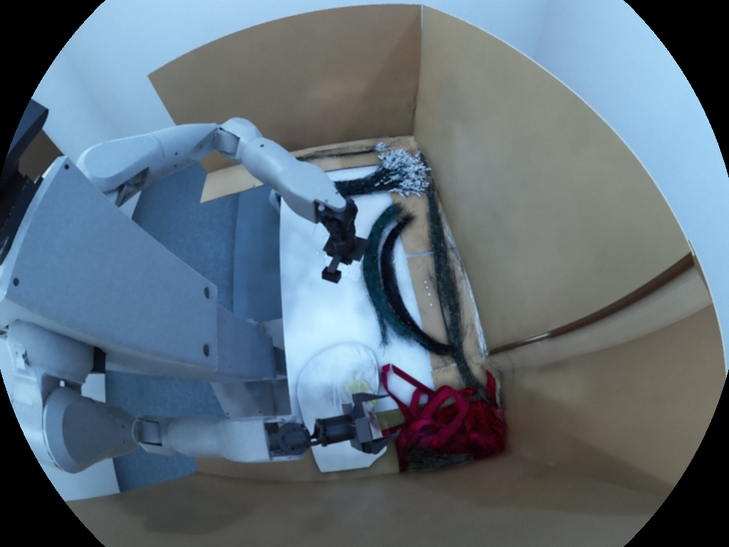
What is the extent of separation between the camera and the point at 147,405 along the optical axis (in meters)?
1.291

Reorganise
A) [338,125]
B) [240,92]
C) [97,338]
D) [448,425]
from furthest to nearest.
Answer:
[338,125] > [240,92] > [448,425] > [97,338]

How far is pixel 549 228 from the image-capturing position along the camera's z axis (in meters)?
0.369

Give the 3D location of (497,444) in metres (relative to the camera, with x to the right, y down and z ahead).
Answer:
(0.367, 0.469, 0.541)

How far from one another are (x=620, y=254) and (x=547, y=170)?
0.616ft

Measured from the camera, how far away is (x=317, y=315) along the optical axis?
750 mm

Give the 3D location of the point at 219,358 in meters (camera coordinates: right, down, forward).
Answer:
(-0.349, 0.205, 0.536)

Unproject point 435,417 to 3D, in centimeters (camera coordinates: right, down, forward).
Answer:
(18.7, 38.1, 59.7)

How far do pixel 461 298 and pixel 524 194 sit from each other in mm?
387

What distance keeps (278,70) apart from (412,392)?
1140 mm

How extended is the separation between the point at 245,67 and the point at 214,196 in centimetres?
57.5

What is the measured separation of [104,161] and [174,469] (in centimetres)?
198.9

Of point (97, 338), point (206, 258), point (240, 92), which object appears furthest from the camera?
point (206, 258)

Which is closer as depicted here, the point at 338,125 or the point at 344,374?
the point at 344,374

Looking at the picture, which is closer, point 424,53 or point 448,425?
point 448,425

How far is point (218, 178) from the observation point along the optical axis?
1.045 m

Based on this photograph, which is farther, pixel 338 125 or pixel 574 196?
pixel 338 125

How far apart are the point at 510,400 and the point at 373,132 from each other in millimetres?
1115

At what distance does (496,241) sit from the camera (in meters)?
0.556

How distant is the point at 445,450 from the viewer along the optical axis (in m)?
0.549

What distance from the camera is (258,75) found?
0.698 m

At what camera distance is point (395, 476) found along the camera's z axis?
516mm

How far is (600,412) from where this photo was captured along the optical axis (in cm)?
25.2
